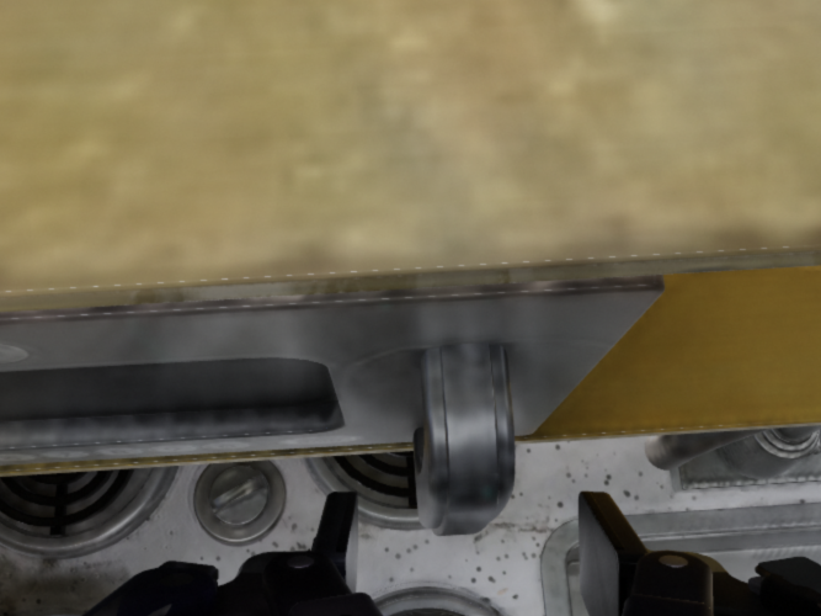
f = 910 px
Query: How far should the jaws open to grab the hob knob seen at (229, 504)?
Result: My estimate is 3.5 centimeters.
